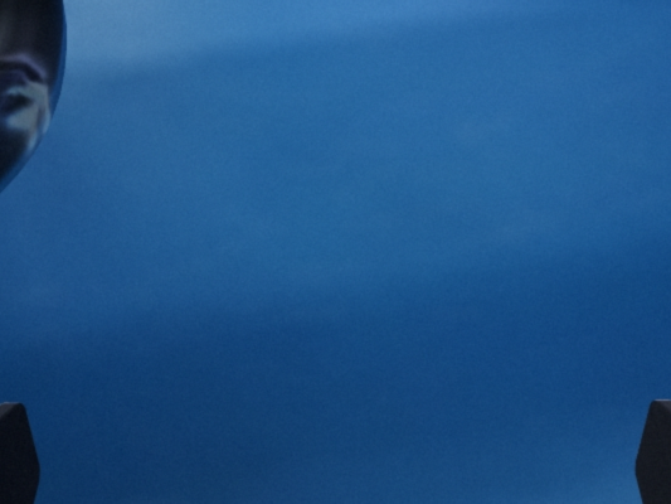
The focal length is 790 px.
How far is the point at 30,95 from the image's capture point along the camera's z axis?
0.880 feet

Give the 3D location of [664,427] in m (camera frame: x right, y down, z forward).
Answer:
(0.045, 0.024, 0.108)

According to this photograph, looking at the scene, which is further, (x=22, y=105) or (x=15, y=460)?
(x=22, y=105)

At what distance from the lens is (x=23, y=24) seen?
278 millimetres

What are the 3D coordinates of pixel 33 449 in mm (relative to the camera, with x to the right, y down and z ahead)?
(-44, 28, 116)

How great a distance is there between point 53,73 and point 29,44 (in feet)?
0.040

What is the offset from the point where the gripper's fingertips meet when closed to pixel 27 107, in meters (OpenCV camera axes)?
(-0.103, -0.075, 0.150)

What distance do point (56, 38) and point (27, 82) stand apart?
0.026 meters

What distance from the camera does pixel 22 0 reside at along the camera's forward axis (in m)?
0.283

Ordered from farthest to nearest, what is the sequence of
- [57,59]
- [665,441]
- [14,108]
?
[57,59] > [14,108] > [665,441]

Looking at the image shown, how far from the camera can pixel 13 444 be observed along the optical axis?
0.109 meters

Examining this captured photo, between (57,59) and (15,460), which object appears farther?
(57,59)

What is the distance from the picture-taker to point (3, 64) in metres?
0.267

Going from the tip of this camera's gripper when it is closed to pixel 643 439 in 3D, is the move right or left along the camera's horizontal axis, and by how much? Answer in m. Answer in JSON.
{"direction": "right", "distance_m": 0.044}

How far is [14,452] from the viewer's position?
0.109m

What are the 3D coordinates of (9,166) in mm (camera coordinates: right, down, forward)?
(-108, -28, 265)

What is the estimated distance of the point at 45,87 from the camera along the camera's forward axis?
0.275 metres

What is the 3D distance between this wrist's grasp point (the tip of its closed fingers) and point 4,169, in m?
0.190

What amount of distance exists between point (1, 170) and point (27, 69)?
0.036 m

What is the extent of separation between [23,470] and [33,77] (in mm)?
191

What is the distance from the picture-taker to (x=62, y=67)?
11.55 inches

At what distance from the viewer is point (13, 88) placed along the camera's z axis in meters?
0.263

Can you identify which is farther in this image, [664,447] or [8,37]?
[8,37]

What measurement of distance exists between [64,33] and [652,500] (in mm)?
266

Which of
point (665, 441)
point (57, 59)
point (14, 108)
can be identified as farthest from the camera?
point (57, 59)
